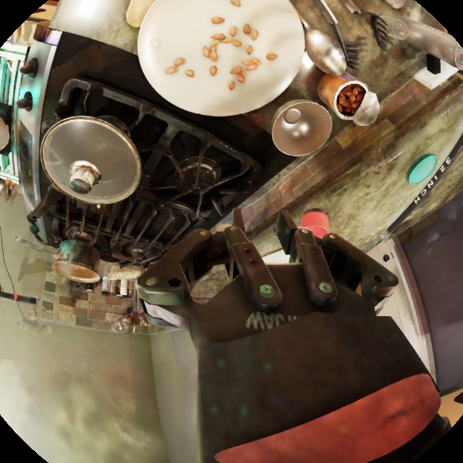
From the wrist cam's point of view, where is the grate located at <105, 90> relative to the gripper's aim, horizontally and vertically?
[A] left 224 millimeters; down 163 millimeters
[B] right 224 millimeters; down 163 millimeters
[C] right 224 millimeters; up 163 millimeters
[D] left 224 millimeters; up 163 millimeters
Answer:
[D]
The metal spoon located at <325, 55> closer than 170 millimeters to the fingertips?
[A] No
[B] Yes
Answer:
[A]
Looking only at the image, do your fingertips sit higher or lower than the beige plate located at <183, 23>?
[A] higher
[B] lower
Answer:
[B]
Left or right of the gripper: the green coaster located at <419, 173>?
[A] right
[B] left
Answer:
[A]
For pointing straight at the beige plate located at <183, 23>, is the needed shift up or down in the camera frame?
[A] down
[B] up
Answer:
[B]
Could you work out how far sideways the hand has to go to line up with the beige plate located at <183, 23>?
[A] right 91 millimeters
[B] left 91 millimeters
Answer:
[B]
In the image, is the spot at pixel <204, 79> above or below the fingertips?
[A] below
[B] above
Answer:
[B]
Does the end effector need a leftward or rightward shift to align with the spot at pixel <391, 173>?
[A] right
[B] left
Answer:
[A]
